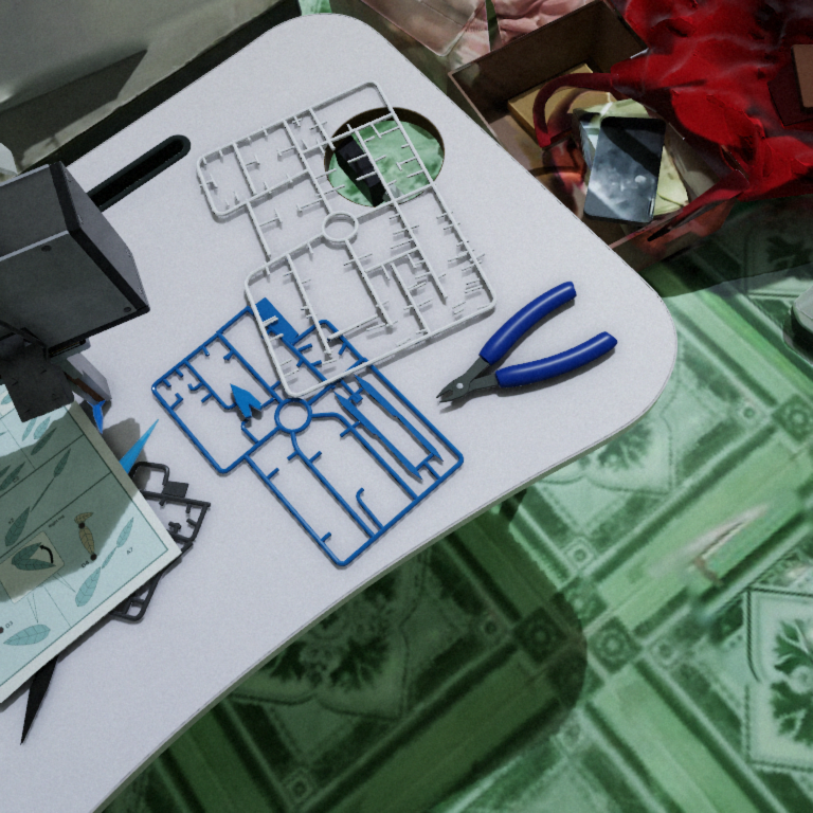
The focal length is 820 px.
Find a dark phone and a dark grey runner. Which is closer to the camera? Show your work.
Dark phone: pixel (608, 199), depth: about 82.5 cm
Dark grey runner: pixel (177, 494), depth: about 51.4 cm
Compare the depths: 51.4 < 82.5
Closer to the camera: dark grey runner
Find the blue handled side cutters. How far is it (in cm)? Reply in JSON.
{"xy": [525, 313], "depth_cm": 52.5}
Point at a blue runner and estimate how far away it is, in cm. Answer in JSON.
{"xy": [275, 491], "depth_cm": 50.7}
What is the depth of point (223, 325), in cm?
55.4
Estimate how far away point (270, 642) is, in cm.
47.8
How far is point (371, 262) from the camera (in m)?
0.56
